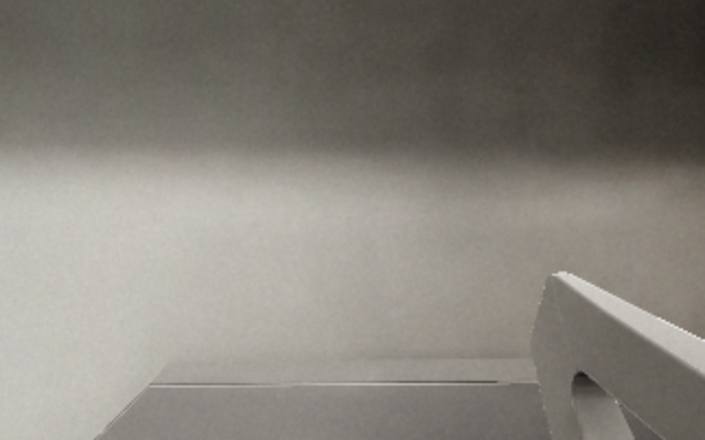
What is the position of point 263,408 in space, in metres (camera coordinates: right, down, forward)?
(-0.095, 0.197, 0.778)

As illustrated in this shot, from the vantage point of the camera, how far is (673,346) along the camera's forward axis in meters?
0.09

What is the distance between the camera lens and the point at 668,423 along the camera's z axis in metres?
0.09

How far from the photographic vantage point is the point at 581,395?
0.11 meters

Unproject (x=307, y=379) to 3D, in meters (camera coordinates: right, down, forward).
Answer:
(-0.052, 0.173, 0.810)

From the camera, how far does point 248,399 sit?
30.55 inches

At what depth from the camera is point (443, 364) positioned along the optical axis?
96.2 centimetres

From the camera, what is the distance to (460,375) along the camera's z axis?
85.9cm

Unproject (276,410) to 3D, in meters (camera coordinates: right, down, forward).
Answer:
(-0.082, 0.199, 0.780)

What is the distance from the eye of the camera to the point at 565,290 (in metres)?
0.11

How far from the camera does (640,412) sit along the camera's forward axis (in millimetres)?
90

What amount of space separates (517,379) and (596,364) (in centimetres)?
75.8

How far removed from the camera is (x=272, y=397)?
2.559 ft
